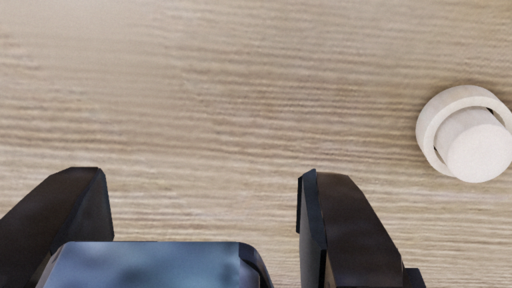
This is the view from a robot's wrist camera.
[INFO] fingertips → the light wooden ring seen at (435,107) (m): 0.141
[INFO] fingertips → pixel (402,34) (m): 0.138
[INFO] fingertips → pixel (262,163) (m): 0.124
